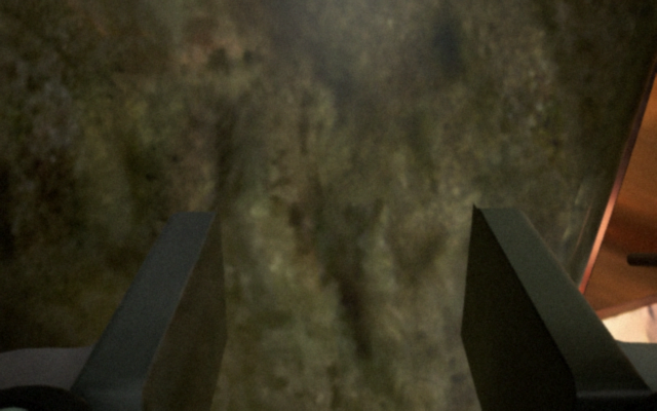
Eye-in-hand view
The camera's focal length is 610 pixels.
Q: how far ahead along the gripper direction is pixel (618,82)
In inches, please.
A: about 7.5in
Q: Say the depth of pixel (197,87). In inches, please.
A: about 10.5in
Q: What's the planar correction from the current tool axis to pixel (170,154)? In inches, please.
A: left 2.8in; down 1.6in
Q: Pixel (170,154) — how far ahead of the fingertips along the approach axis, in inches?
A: about 6.8in
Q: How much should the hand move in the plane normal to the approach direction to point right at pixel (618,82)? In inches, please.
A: right 4.9in; down 0.5in
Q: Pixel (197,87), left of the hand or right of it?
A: left
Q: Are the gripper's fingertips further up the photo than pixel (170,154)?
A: no
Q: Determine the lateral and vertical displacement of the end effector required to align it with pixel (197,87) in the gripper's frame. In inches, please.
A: left 2.3in; down 0.6in
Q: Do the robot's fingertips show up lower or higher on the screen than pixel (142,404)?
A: higher
